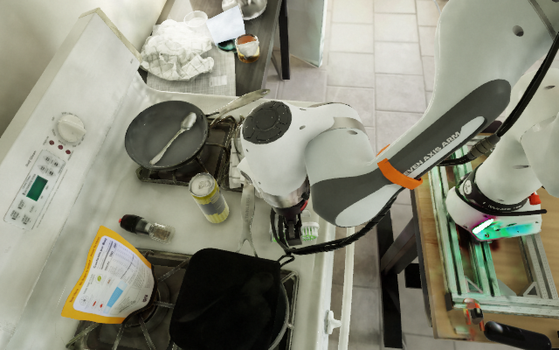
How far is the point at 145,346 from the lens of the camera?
0.696 metres

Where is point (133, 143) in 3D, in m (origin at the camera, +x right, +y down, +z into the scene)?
(-0.365, -0.077, 0.849)

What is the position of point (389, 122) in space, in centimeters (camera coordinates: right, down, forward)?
(65.5, -31.3, 201.5)

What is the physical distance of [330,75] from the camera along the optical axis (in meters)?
2.224

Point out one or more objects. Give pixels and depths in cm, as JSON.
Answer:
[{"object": "white rectangular sheet", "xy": [222, 32], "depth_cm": 134.2}, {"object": "pepper grinder", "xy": [132, 227], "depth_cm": 75.9}, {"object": "black rounded-square slab", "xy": [232, 297], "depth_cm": 60.1}, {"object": "dark grey frying pan", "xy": [150, 135], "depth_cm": 88.1}]

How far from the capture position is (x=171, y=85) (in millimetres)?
1243

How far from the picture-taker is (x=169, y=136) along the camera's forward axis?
87.6 cm

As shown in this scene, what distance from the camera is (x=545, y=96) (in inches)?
23.17

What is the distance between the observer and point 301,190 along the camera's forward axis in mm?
544

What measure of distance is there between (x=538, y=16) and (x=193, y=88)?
1083 millimetres

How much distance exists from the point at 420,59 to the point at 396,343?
175.5 cm

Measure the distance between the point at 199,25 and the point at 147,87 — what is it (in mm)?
527

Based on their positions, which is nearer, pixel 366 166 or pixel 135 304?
pixel 366 166

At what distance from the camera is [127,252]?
24.24 inches

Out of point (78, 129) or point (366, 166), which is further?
point (78, 129)

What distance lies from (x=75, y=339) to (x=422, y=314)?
4.463 ft

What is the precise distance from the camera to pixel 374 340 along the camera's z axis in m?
1.462

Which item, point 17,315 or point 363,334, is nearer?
point 17,315
